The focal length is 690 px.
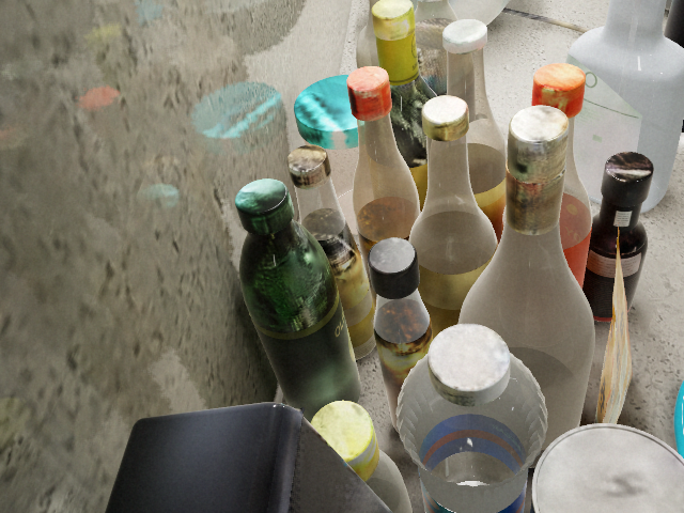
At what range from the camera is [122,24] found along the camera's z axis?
32.6cm

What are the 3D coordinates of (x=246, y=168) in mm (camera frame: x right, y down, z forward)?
(-70, -64, 506)

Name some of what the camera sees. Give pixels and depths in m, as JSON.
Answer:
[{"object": "green glass bottle", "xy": [275, 280], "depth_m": 0.438}]

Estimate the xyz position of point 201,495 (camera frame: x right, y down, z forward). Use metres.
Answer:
(-0.037, 0.062, 0.180)

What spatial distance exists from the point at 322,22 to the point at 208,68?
400 mm

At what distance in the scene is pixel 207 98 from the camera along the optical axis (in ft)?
1.42

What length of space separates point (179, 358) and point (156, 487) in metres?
0.20

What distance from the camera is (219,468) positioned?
0.602 feet

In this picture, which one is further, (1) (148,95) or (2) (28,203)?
(1) (148,95)

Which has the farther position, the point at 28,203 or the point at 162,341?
the point at 162,341

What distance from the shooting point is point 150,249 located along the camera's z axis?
34.8 centimetres

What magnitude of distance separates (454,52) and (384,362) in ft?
0.69

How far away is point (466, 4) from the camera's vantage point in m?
0.83

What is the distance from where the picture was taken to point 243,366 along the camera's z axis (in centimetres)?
48.7

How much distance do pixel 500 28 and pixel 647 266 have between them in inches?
17.18

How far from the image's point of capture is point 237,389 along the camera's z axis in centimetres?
47.5

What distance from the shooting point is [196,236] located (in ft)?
1.34

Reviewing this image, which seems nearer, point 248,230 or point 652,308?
point 248,230
